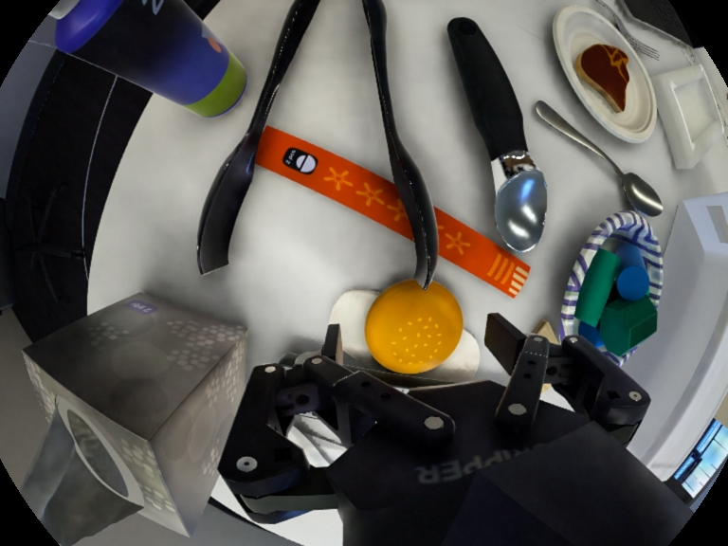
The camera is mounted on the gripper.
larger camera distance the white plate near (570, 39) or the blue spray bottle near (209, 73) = white plate
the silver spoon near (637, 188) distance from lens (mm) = 175
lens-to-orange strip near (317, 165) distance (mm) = 174
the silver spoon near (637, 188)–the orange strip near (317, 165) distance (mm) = 301
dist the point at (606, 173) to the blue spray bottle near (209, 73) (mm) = 315
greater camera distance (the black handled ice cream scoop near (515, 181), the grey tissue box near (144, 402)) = black handled ice cream scoop
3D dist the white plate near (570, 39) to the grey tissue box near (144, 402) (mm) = 406
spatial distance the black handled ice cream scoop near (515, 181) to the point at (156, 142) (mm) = 274
